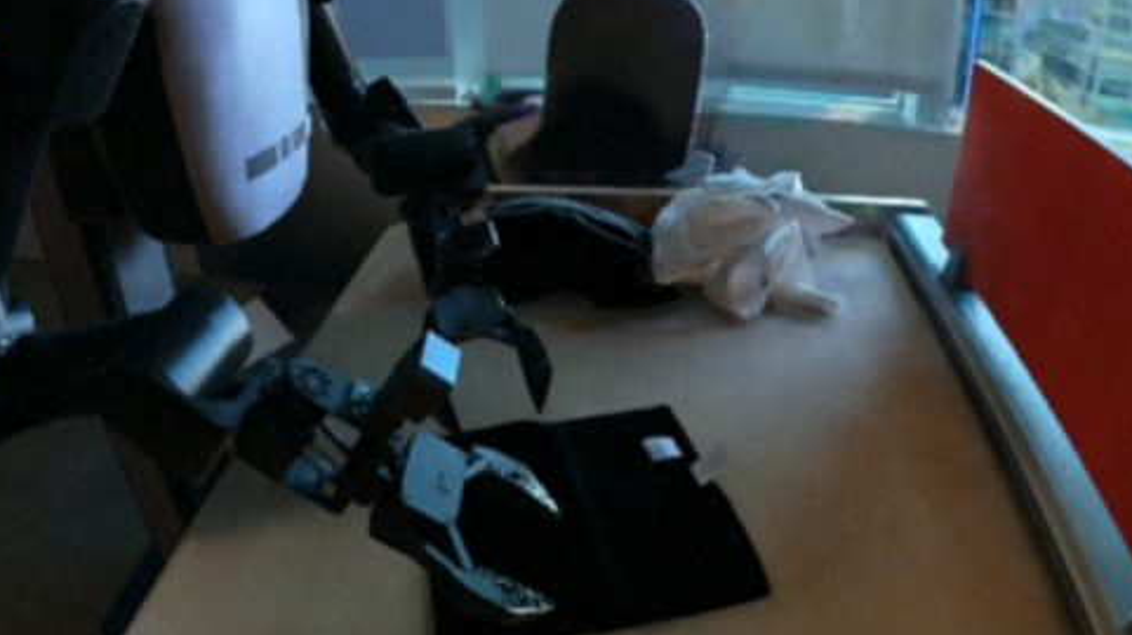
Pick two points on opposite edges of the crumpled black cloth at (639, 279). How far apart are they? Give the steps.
Actual span ~ 13.7 cm
Opposite edges: (598, 254), (675, 301)
Span in the image = sqrt((675 - 598)**2 + (301 - 254)**2) = 90 px
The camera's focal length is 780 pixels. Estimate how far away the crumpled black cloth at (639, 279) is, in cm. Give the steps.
Distance from the camera = focal length * actual span / span in the image = 780 * 13.7 / 90 = 118.7 cm
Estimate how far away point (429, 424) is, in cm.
93.7
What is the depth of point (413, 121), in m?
1.111
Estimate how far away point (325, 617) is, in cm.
67.6
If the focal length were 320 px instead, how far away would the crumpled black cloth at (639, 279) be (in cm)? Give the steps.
Distance from the camera = focal length * actual span / span in the image = 320 * 13.7 / 90 = 48.7 cm
